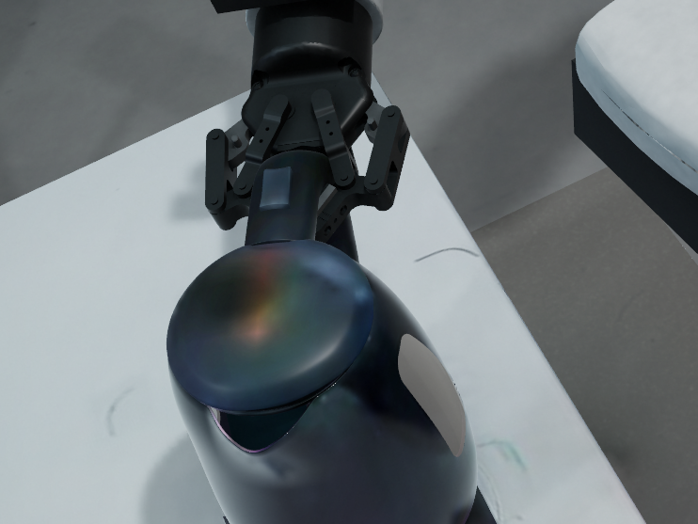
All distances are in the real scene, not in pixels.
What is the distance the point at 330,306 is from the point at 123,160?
51.4cm

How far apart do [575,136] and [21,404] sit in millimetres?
1267

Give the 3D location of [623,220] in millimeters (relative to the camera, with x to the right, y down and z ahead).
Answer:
(355, -54, 2208)

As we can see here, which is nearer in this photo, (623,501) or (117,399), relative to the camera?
(623,501)

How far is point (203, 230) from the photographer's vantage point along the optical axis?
1.292 m

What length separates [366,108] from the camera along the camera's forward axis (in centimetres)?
103.0

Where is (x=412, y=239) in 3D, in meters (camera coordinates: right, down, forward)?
(0.046, -0.016, 1.224)

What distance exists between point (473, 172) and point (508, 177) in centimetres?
5.2

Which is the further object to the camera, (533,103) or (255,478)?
(533,103)

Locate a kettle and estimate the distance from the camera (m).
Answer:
(303, 404), 0.886 m

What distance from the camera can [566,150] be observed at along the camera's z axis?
232.1 cm

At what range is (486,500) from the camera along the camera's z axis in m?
1.057

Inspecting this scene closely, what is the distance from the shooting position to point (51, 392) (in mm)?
1224

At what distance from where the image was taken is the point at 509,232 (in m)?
2.250

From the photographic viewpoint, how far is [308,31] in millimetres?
1032

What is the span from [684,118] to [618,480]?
673 mm

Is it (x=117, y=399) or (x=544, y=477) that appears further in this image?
(x=117, y=399)

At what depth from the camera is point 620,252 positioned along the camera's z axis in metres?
2.173
